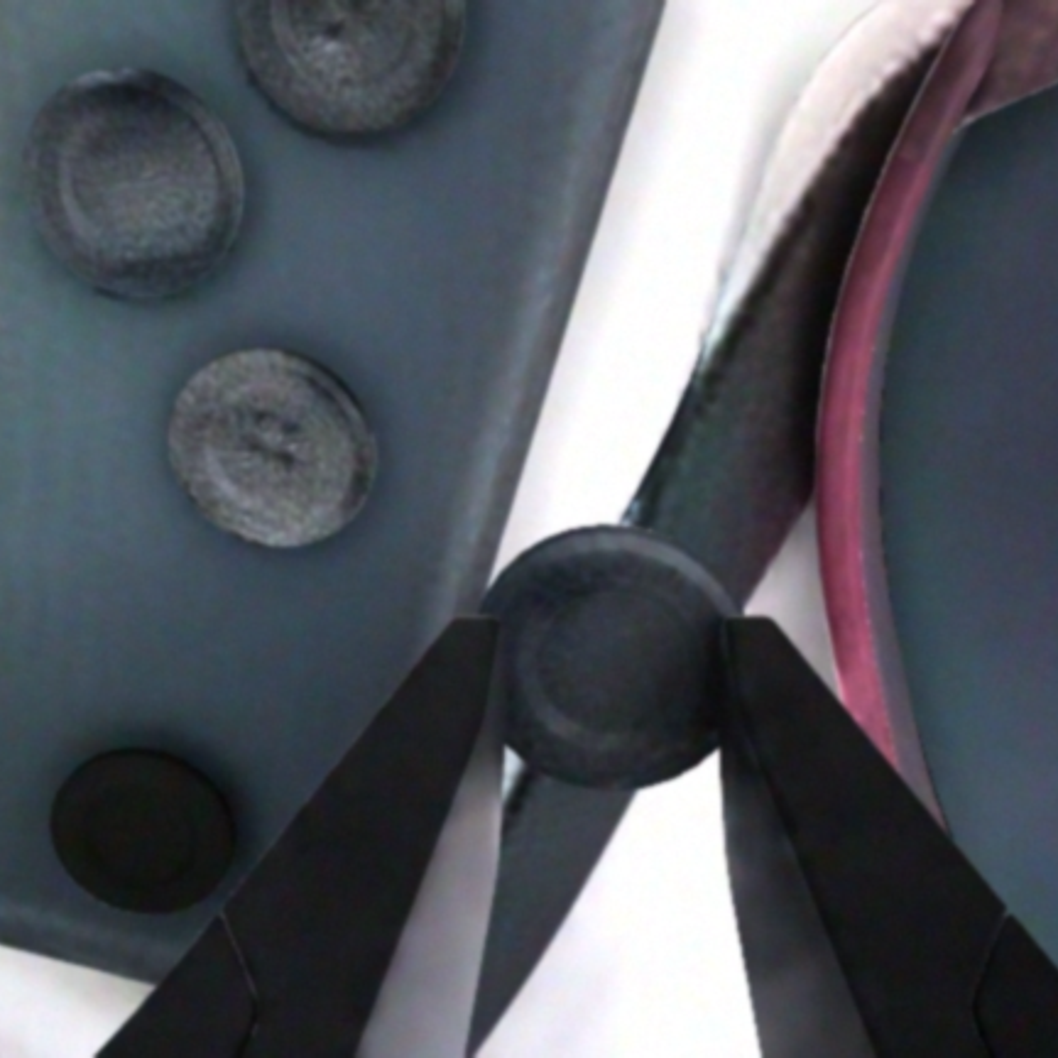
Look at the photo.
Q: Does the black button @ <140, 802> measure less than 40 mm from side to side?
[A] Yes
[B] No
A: [A] Yes
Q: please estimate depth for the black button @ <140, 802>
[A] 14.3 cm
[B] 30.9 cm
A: [A] 14.3 cm
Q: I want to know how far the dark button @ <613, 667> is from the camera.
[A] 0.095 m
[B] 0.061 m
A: [A] 0.095 m
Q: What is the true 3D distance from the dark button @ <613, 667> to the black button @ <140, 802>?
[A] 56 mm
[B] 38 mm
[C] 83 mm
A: [C] 83 mm
